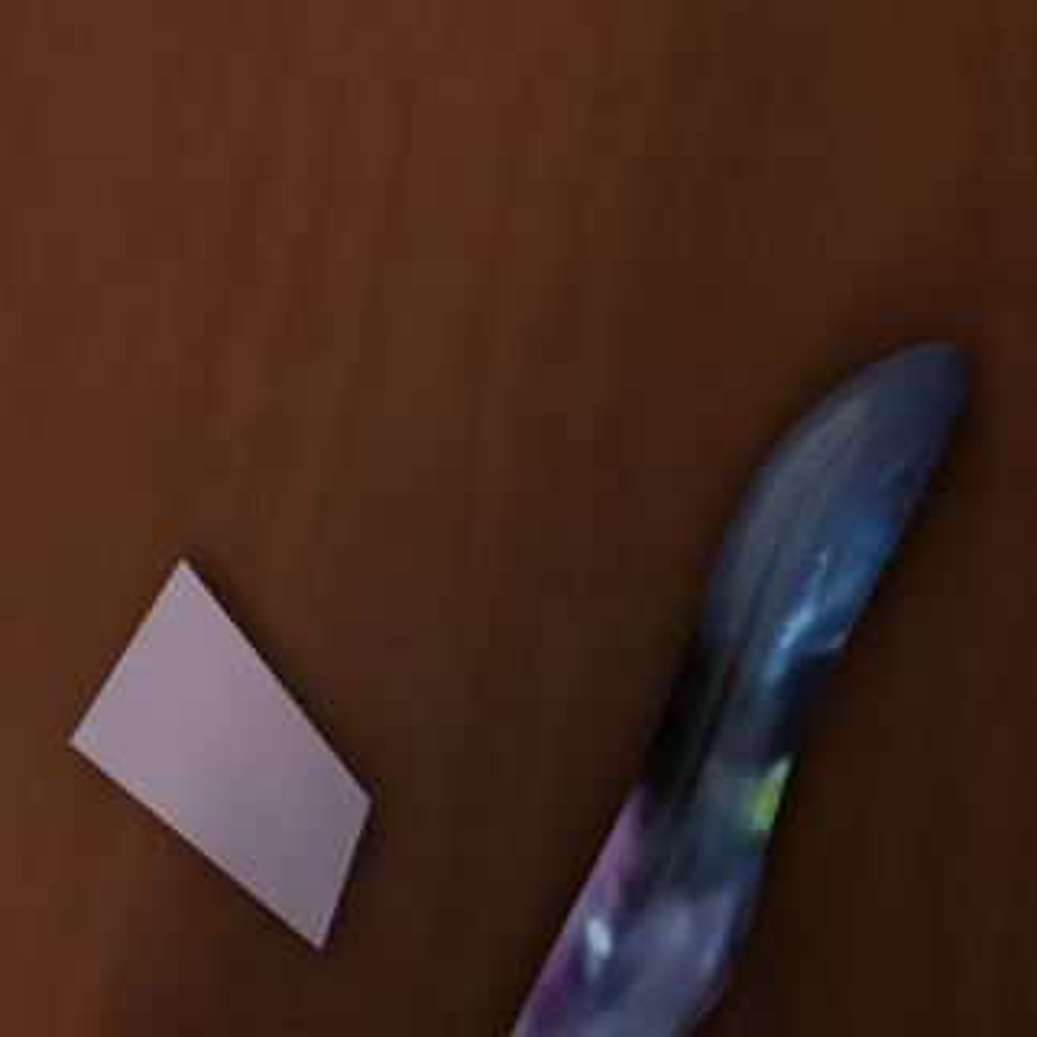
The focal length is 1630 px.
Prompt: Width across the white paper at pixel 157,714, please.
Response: To grasp the white paper at pixel 157,714, the gripper must open about 3.8 centimetres.

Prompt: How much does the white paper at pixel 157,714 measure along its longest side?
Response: End to end, the white paper at pixel 157,714 spans about 7.3 centimetres.

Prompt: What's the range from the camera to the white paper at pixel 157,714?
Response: Measured from the camera, the white paper at pixel 157,714 is 37.6 centimetres away.

